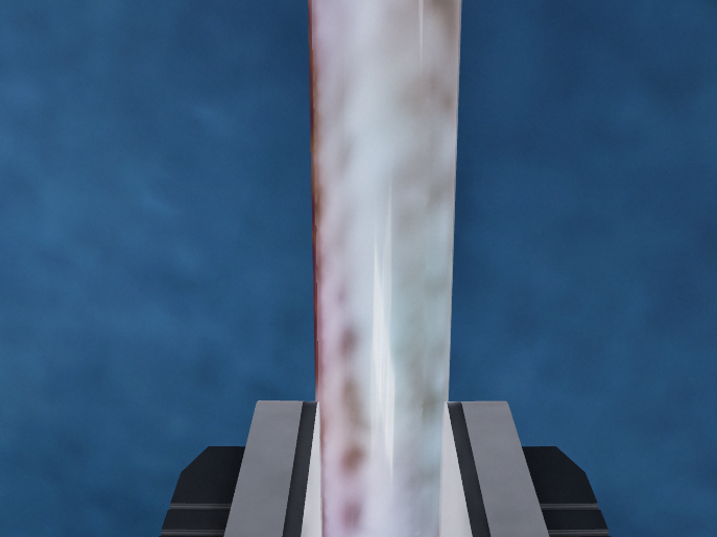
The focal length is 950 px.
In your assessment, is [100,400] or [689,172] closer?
[689,172]

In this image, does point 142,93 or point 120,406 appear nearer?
point 142,93

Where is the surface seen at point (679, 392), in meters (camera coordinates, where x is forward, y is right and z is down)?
(0.185, 0.063, 0.024)

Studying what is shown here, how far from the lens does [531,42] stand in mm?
167

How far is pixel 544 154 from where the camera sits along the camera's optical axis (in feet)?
0.568

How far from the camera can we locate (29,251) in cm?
18.8

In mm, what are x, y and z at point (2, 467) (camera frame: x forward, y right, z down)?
(204, -77, 43)

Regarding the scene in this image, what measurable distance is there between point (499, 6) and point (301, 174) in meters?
0.047

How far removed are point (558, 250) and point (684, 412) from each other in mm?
42

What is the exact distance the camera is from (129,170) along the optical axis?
0.181 meters

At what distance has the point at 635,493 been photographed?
19.2cm

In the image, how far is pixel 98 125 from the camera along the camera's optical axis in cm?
17.9

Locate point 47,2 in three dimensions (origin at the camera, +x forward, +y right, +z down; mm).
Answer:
(173, -56, -48)

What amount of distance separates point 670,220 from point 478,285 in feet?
0.122

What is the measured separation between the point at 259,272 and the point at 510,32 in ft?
0.214

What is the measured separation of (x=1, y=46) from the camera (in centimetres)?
17.6

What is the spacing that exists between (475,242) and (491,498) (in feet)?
0.319

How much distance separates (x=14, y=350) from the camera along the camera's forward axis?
0.641 ft

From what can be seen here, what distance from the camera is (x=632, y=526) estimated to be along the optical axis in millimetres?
195

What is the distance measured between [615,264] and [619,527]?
5.7cm
